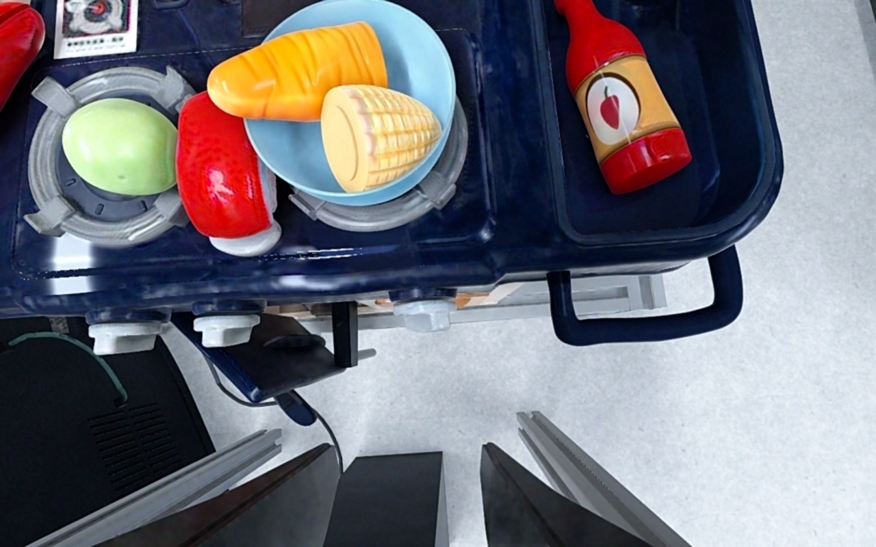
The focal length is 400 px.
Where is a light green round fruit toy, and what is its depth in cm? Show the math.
Position in the image: (120, 153)
Edges: (119, 193), (120, 98)
Apparent span = √((120 - 119)² + (193 - 98)²) = 95 px
True span ≈ 3.3 cm
Depth = focal length × true span / apparent span = 400 × 3.3 / 95 = 13.9 cm
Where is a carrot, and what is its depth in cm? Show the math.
Position in the image: (304, 60)
Edges: (209, 95), (384, 60)
Apparent span = √((384 - 209)² + (95 - 60)²) = 178 px
True span ≈ 5.6 cm
Depth = focal length × true span / apparent span = 400 × 5.6 / 178 = 12.6 cm
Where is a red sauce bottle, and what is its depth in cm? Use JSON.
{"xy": [621, 117], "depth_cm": 16.1}
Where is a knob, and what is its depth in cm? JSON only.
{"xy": [427, 322], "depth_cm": 16.8}
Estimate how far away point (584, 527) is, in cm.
4.7
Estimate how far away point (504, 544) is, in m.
0.068
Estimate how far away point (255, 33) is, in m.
0.180
